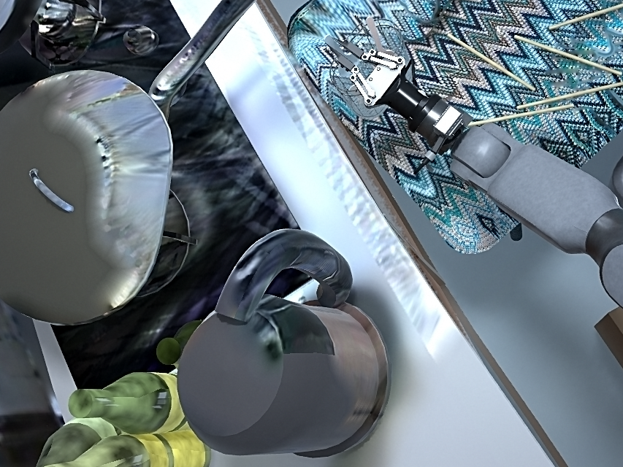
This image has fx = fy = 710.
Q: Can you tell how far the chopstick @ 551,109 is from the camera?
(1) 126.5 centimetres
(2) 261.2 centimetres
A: 1
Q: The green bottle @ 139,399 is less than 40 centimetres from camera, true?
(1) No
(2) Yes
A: 1
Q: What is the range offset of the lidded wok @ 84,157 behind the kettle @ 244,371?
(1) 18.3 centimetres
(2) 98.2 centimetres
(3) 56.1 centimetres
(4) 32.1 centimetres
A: 1
